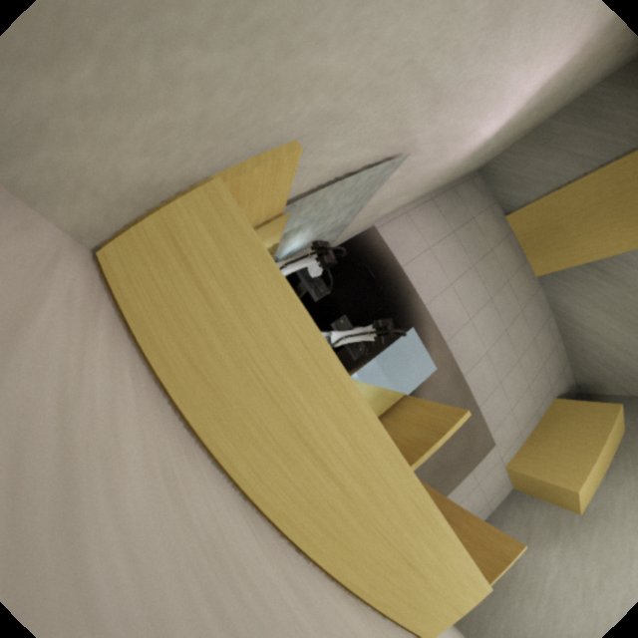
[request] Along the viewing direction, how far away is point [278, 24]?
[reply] 23.5 cm
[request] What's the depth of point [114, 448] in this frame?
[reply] 21.7 cm
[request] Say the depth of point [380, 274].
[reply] 240.4 cm
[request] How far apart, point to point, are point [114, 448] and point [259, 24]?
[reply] 49.9 cm
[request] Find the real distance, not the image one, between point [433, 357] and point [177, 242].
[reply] 239.8 cm
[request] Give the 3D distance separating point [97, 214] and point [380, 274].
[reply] 222.8 cm
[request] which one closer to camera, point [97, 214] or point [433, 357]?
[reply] point [97, 214]
